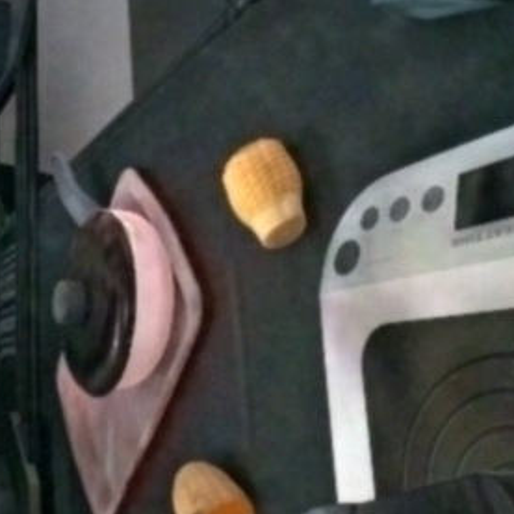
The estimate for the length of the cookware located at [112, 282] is 11 centimeters.
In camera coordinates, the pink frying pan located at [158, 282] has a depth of 41 centimeters.
